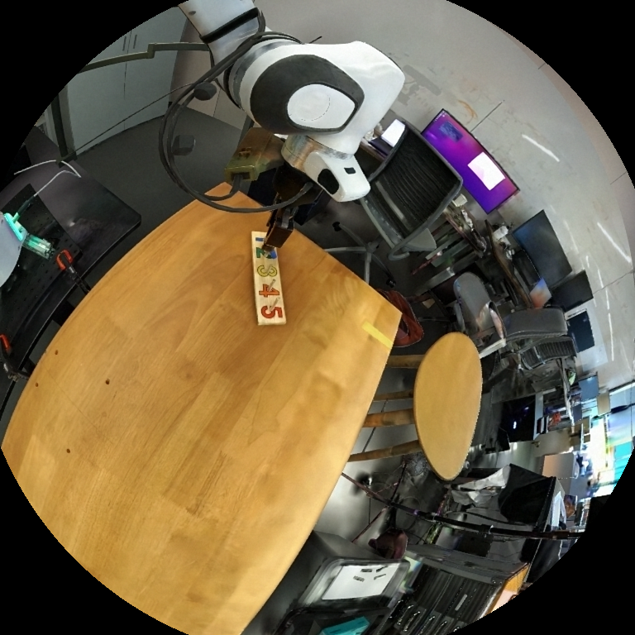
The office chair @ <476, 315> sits one hundred forty-four centimetres from the camera.
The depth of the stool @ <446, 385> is fifty-six centimetres.
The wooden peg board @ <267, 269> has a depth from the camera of forty-five centimetres.
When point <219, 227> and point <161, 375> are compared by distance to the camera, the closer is point <161, 375>.
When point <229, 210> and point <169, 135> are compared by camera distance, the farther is point <229, 210>.
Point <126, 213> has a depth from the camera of thirty-seven centimetres.
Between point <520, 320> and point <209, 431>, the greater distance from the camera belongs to point <520, 320>.
